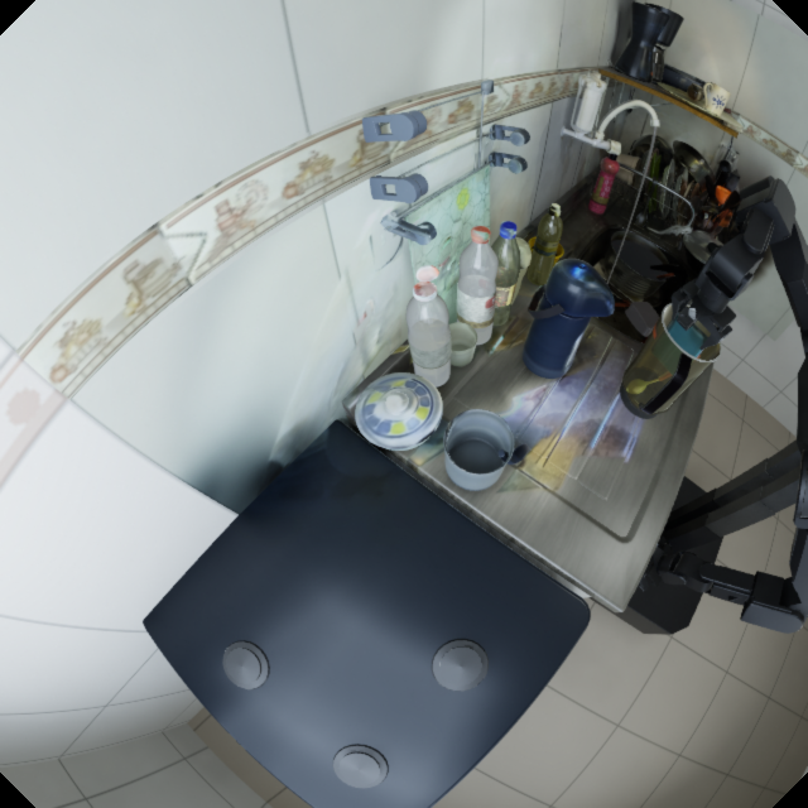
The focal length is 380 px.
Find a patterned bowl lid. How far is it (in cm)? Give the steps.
Position in the image: (397, 422)
Edges: (355, 410), (443, 410)
Span in pixels = 443 - 355 = 88 px
Actual span ≈ 16.0 cm
Distance = focal length * actual span / span in pixels = 380 * 16.0 / 88 = 69.1 cm
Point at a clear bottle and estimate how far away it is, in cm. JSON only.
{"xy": [471, 264], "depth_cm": 64.6}
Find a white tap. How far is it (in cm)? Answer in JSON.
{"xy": [594, 91], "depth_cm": 62.1}
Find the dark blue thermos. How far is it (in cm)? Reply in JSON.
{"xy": [564, 317], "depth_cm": 62.6}
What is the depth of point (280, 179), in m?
0.331
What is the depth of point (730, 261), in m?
0.390
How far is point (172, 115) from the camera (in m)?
0.201
